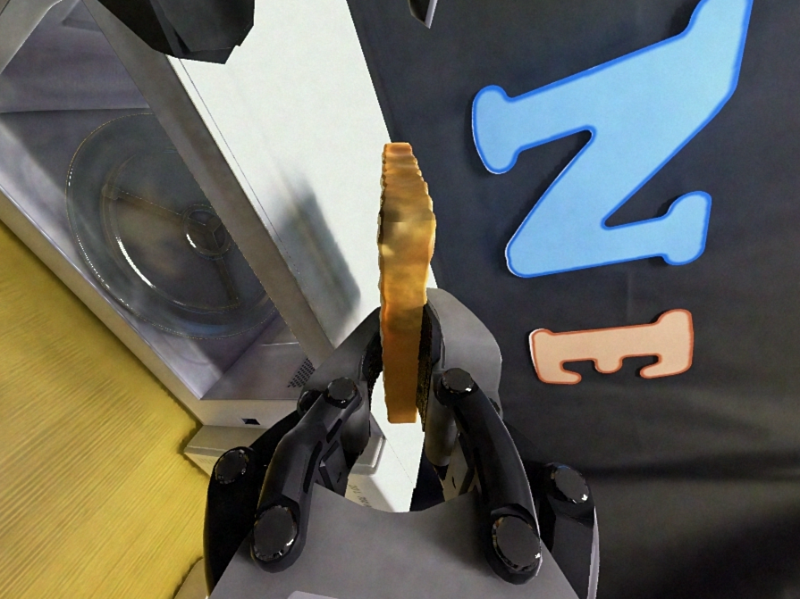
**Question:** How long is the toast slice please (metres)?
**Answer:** 0.126 metres

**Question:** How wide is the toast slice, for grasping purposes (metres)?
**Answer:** 0.014 metres

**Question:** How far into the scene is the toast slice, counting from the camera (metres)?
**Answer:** 0.085 metres

